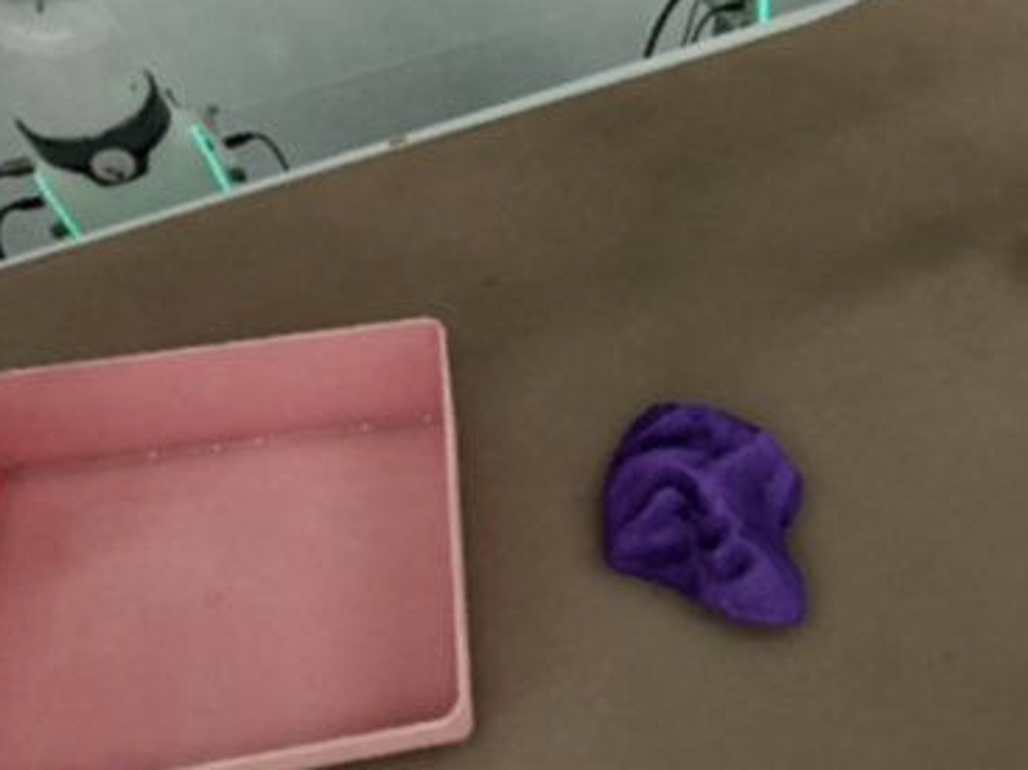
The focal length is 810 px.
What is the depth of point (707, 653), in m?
0.494
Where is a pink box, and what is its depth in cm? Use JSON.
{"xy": [12, 525], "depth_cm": 52.5}
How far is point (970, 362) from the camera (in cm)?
62.2
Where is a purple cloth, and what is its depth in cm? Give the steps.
Position in the image: (718, 471)
Edges: (704, 406), (704, 604)
Apparent span = 604 - 406 = 198 px
Real span ≈ 12.4 cm
Distance = focal length * real span / apparent span = 810 * 12.4 / 198 = 50.7 cm
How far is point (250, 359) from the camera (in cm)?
50.6
